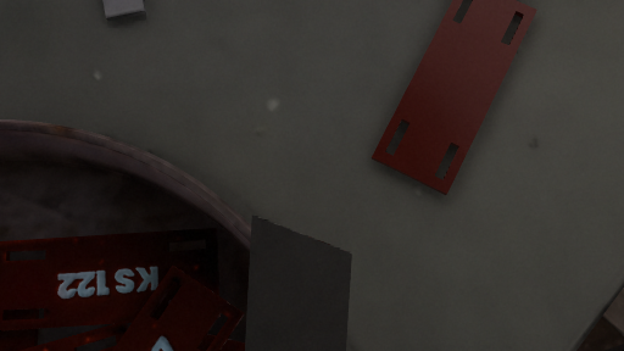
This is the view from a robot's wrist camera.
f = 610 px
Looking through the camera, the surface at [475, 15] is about 216 mm away.
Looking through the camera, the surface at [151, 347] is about 185 mm away.
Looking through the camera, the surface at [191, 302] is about 187 mm away.
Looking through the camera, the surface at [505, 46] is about 213 mm away.
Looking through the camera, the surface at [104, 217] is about 203 mm away.
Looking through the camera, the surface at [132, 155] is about 176 mm away.
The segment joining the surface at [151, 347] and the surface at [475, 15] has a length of 155 mm.
